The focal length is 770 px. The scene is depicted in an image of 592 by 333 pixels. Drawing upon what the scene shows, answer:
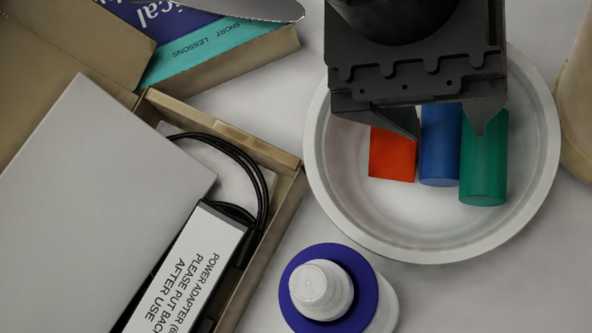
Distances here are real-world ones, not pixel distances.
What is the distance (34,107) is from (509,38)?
12.77 inches

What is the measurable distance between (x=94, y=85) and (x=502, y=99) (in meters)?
0.272

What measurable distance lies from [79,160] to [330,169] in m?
0.162

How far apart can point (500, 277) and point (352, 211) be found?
0.357 feet

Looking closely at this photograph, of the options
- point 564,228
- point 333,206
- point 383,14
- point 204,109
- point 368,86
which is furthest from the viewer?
point 204,109

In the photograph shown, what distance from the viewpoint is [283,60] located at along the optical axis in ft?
1.866

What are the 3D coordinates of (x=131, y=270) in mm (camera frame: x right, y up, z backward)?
(-108, -68, -508)

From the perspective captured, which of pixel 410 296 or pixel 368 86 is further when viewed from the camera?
pixel 410 296

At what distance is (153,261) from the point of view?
513 millimetres

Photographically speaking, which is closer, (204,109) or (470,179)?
(470,179)

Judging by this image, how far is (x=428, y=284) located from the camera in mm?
510

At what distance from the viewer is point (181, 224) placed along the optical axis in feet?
1.701

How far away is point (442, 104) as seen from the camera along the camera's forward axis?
504 mm

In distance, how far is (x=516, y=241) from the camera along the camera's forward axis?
50.6 cm

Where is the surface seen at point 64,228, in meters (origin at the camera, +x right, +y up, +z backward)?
(-0.148, -0.040, -0.495)

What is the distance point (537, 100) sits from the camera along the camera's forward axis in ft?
1.527

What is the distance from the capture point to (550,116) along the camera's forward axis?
1.503 ft

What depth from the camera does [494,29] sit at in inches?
13.78

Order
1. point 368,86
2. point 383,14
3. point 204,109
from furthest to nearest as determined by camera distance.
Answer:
1. point 204,109
2. point 368,86
3. point 383,14

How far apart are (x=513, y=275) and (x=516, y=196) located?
59 mm

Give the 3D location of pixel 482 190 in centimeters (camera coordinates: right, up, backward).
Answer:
(11.4, -1.5, -47.2)

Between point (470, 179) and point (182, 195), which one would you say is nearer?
point (470, 179)

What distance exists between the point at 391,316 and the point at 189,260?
0.451ft
